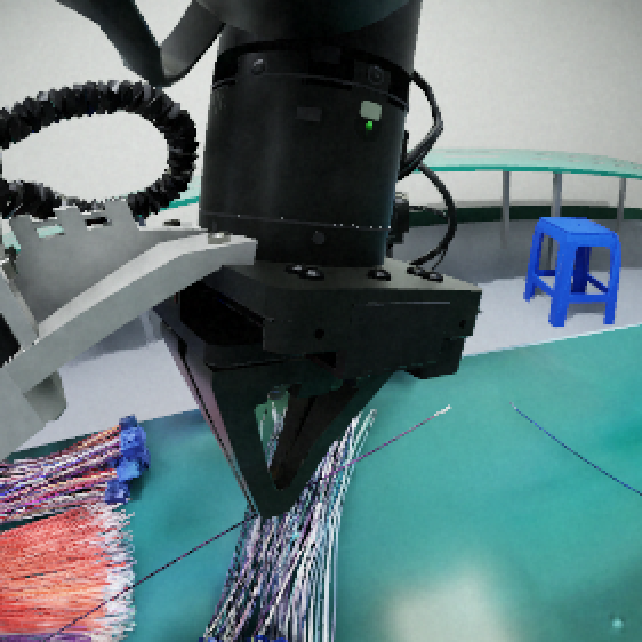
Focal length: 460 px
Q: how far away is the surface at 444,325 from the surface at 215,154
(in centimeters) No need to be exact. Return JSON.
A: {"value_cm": 7}
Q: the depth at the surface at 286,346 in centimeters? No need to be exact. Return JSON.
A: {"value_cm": 9}
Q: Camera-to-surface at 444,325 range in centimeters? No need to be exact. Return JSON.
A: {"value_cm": 11}
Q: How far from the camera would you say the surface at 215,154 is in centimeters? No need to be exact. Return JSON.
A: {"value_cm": 11}
